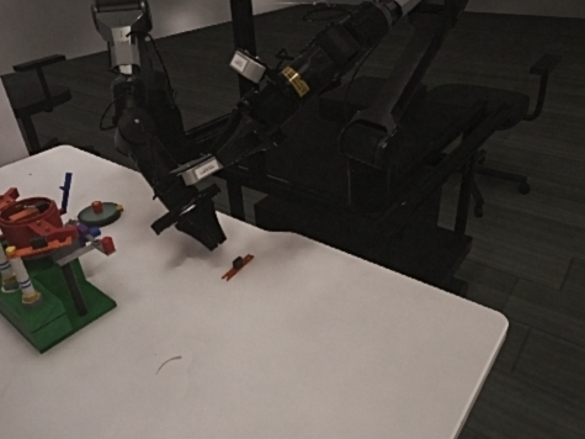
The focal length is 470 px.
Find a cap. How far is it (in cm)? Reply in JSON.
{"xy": [90, 220], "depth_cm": 92.6}
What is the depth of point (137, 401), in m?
0.581
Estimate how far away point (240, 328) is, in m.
0.679
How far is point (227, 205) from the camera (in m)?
2.465
